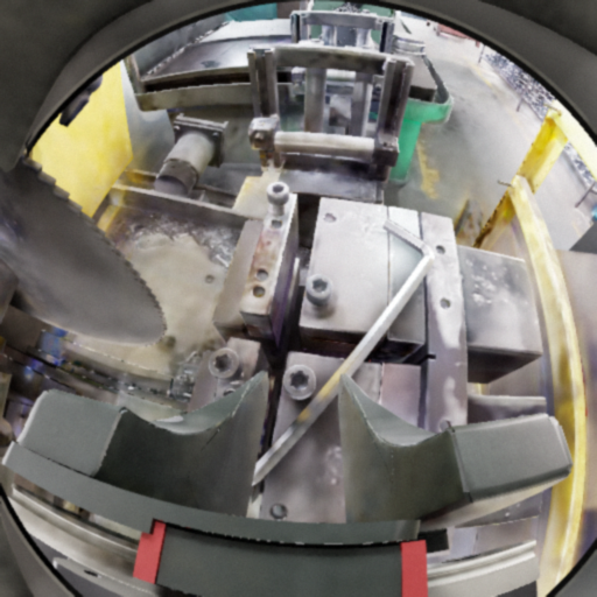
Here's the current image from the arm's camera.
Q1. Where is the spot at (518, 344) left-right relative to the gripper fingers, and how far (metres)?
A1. Right by 0.162 metres.

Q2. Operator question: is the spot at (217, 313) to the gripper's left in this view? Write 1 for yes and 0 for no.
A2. 1

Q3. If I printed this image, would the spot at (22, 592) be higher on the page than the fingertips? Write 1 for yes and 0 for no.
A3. 0.

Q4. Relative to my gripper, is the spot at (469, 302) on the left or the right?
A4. Right.

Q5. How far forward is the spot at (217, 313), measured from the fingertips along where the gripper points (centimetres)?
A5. 7.3 centimetres.

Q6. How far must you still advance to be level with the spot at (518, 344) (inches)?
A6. 1.7 inches.

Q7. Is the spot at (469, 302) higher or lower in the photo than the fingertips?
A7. Higher.

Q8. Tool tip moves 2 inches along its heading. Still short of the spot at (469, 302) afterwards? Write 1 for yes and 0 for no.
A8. 1

